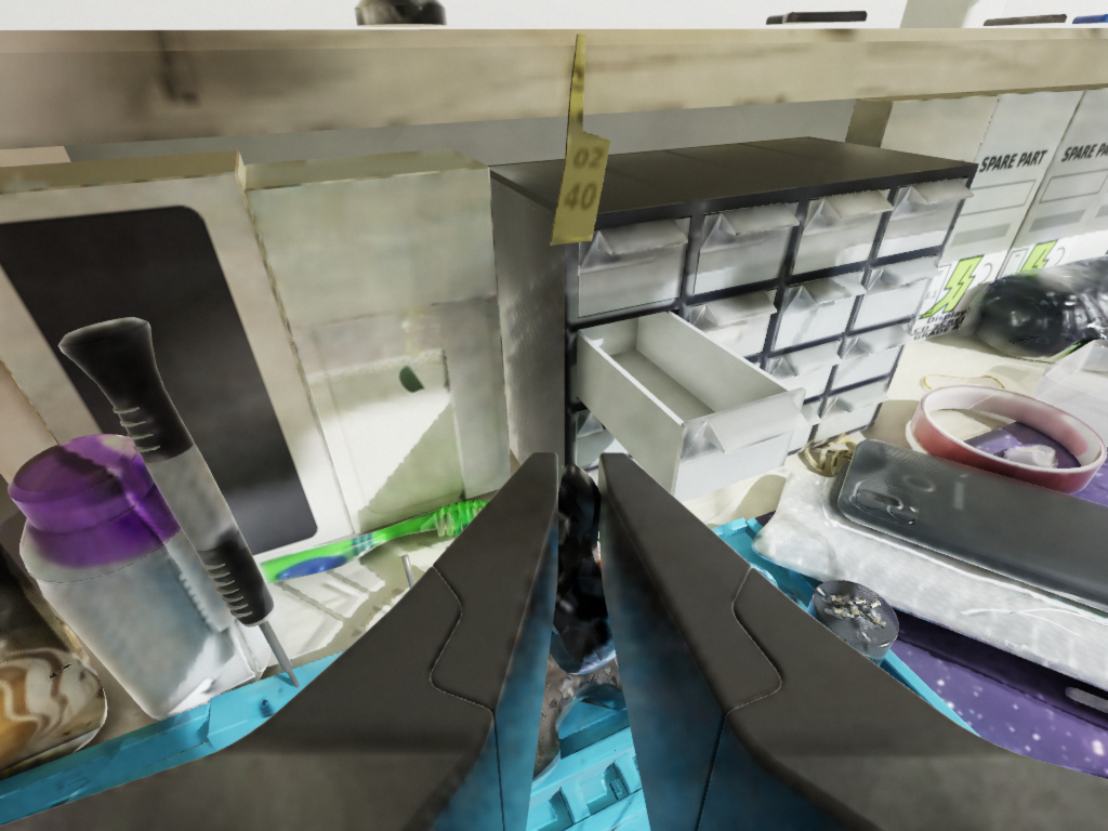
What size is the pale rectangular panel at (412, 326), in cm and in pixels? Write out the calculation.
Physical size ≈ 16.3 cm
Endpoints: (358, 156), (467, 498)
Size in pixels = √((467 − 358)² + (498 − 156)²) = 359 px
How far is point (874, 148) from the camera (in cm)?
28.6
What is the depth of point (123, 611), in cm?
15.4
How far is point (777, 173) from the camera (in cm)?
23.4
